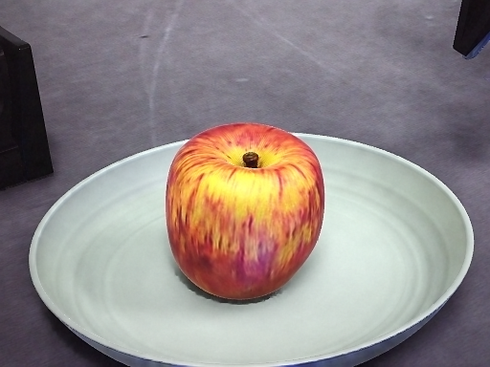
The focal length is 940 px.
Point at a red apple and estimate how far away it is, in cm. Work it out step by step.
Pixel: (269, 198)
Edge pixels: (245, 123), (245, 299)
Span in the image = 299 - 123 = 176 px
Real span ≈ 7.8 cm
Distance from the camera = focal length × real span / span in the image = 940 × 7.8 / 176 = 41.7 cm
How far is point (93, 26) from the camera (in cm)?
76.5
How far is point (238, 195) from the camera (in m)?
0.382
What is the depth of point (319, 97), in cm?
61.9
